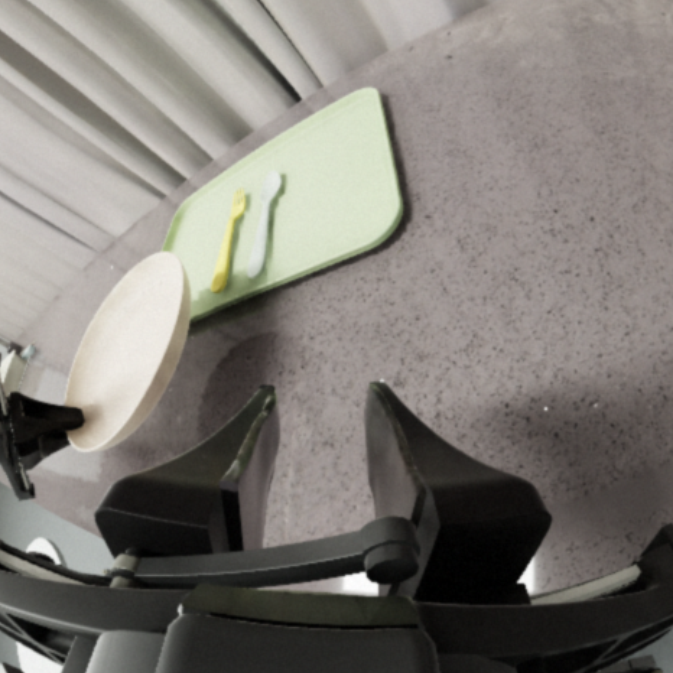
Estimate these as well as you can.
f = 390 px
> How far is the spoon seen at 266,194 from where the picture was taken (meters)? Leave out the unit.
0.430
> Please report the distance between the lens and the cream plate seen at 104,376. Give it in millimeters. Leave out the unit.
337
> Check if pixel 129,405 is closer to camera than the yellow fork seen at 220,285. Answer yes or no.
yes
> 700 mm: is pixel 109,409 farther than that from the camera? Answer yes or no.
no
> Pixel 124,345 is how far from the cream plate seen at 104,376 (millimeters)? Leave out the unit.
40
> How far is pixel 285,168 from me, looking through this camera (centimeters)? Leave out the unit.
44.3
